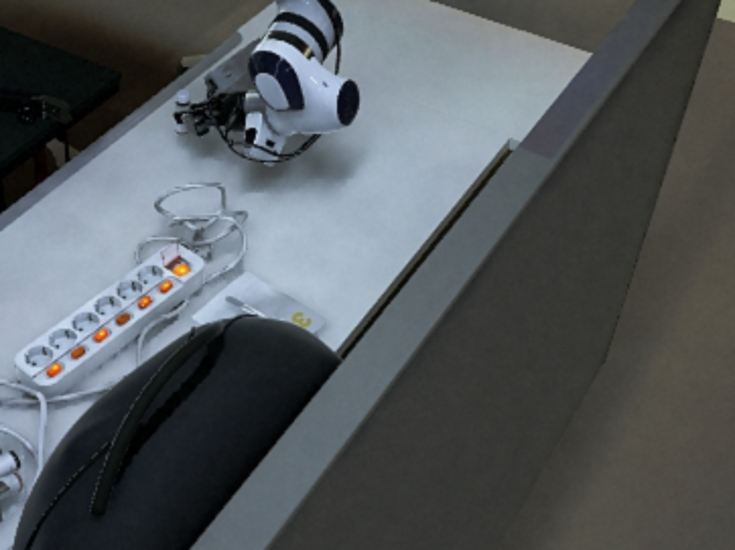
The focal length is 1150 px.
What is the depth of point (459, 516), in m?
1.664
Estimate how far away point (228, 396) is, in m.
0.962
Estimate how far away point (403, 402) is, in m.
1.113
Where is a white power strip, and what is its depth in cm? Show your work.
Position in the image: (82, 352)
Opposite edges: (23, 385), (200, 252)
Apparent size = √((200 - 23)² + (385 - 252)²) = 221 px
Physical size ≈ 32.5 cm
Distance = focal length · physical size / apparent size = 1150 · 32.5 / 221 = 169.1 cm
